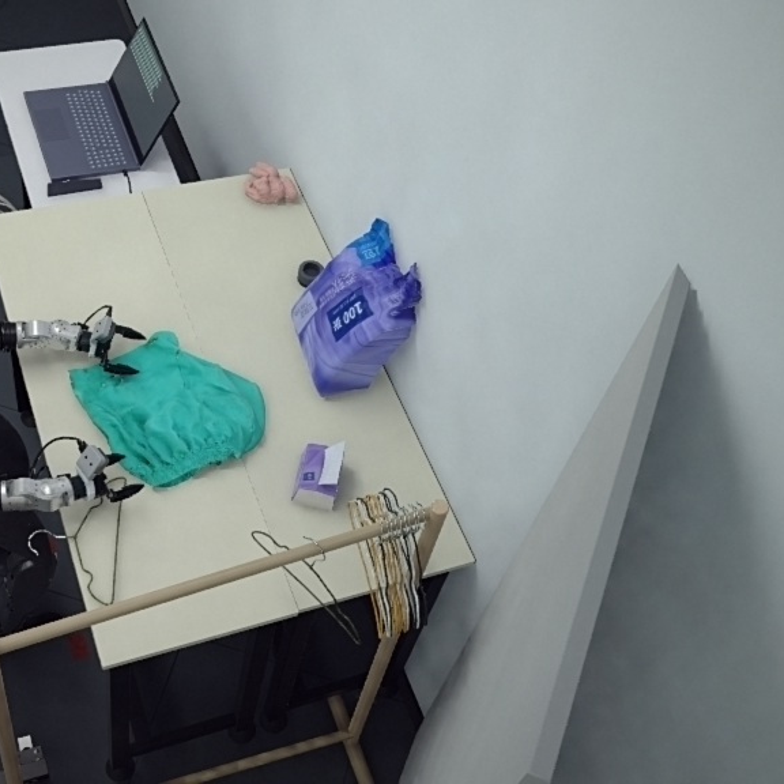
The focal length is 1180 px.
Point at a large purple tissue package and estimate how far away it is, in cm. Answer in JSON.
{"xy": [335, 345], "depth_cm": 258.4}
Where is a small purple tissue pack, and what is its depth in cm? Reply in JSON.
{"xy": [313, 487], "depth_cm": 245.6}
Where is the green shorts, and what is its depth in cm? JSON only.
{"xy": [192, 399], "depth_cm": 255.2}
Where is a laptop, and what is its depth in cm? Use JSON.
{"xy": [136, 98], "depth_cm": 328.9}
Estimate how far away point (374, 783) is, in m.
2.960
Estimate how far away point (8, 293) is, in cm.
272.2
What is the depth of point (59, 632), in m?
1.922
